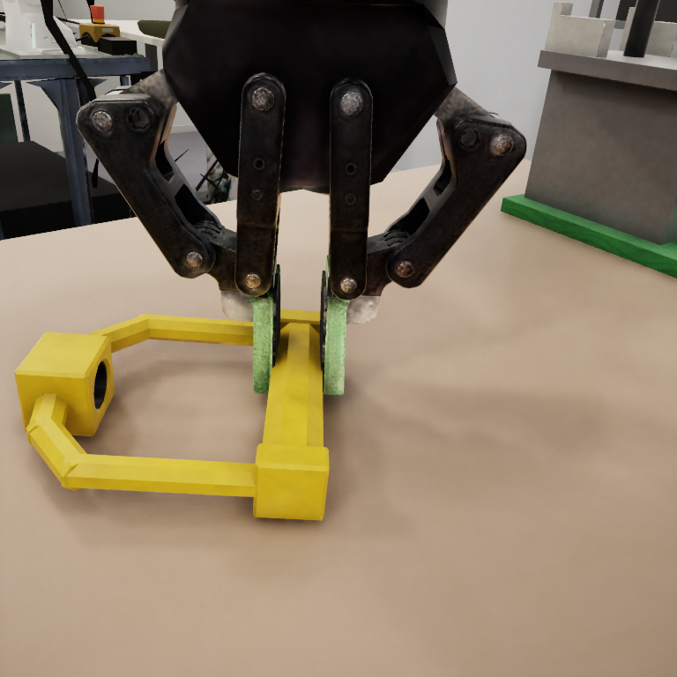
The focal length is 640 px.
**Camera-to-handle at 67,364 range? Answer in meters. Just the number.**
0.200

**Estimate the camera's range to the spot at 189,498. Answer in meters. Just the number.**
0.187

**How far apart, point to point, are the handle at 67,364 and the spot at 553,639? Answer in meters. Just the number.**
0.157

**need distance the spot at 619,610 to the spot at 290,266
Answer in meters. Just the number.**
0.231

**Who's closer to the camera, the spot at 10,659 or the spot at 636,424?**
spot at 10,659

